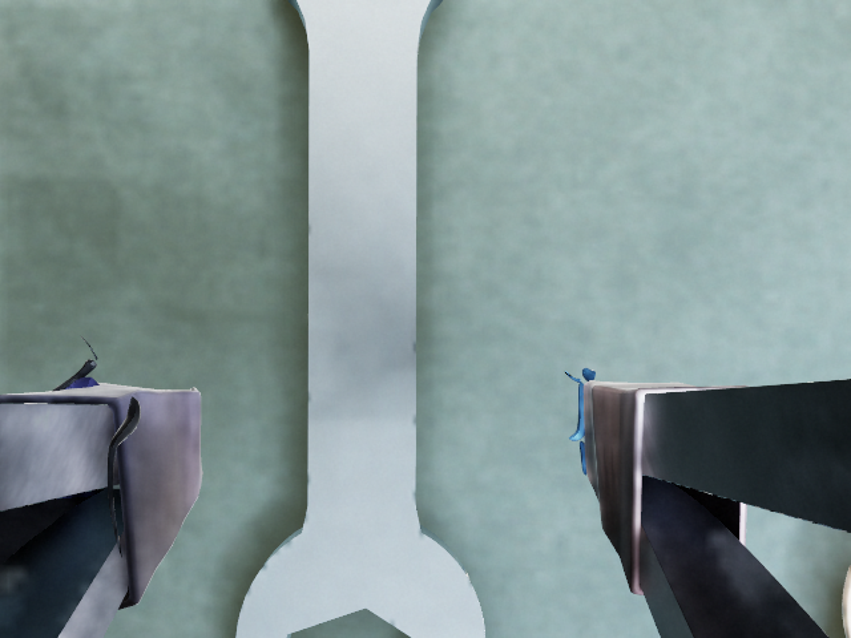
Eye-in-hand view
1. Work out how far the point at (355, 297) is from the camera's viewpoint.
1: 0.163 meters
2: 0.351 meters
1
2. Need the left-right offset of the toy spanner at (364, 241) wrt the fingertips.
Left: 0.005 meters.
3. If I wanted my jaws lined up with the point at (355, 297), how far would I slide sideways?
Left: 0.007 meters.
4. How far from the tips of my gripper is the point at (376, 88)?
1: 0.135 meters
2: 0.063 meters
2
